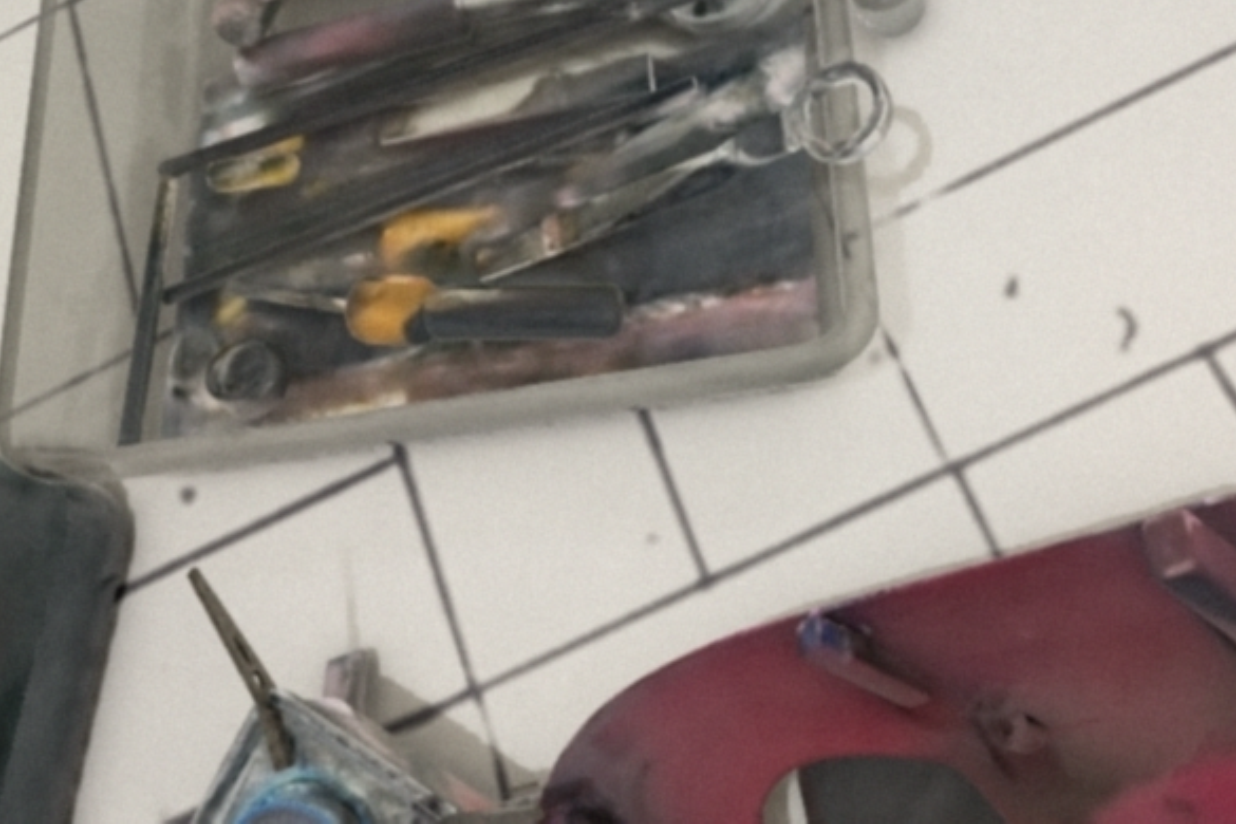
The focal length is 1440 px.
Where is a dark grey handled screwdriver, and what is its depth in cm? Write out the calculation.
Position in the image: (529, 313)
Edge pixels: (425, 278), (425, 344)
Size in the image = 344 − 278 = 66 px
True size ≈ 2.6 cm
Distance from the camera = focal length × true size / size in the image = 1440 × 2.6 / 66 = 56.7 cm
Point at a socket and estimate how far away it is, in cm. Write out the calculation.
Position in the image: (246, 358)
Edge pixels: (218, 350), (275, 407)
Size in the image = √((275 − 218)² + (407 − 350)²) = 81 px
True size ≈ 3.3 cm
Distance from the camera = focal length × true size / size in the image = 1440 × 3.3 / 81 = 58.7 cm
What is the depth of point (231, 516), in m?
0.595
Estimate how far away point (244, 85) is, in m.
0.630
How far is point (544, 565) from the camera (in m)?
0.551
